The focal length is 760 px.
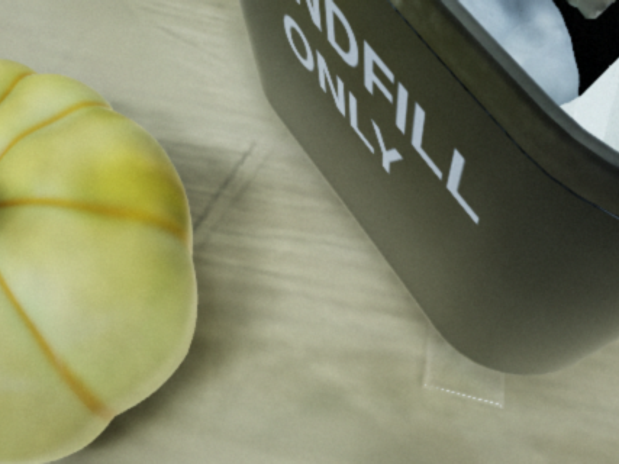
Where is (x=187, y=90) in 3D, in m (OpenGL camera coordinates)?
(-0.049, 0.057, -0.307)

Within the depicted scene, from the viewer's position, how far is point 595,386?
25.7 centimetres

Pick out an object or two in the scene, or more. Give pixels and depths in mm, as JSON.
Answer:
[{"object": "black trash bin", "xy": [571, 248], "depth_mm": 138}]

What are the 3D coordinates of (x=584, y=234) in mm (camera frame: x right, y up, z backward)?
(48, 0, -131)

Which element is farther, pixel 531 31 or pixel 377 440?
pixel 377 440

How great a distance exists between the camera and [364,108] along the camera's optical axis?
187 mm

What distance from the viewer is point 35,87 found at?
23.3 centimetres

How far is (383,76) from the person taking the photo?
163 millimetres

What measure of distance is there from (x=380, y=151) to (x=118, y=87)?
0.15m

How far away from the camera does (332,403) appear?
0.26 meters

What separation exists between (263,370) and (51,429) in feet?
0.25

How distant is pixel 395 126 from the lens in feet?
0.57

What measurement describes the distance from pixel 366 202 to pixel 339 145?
0.071 feet

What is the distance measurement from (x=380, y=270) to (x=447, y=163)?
0.12 m

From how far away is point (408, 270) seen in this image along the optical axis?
0.24 metres

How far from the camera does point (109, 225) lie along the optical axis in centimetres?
21.6

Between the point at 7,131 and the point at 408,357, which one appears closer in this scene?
the point at 7,131

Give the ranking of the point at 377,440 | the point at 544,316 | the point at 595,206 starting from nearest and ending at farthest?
the point at 595,206 → the point at 544,316 → the point at 377,440
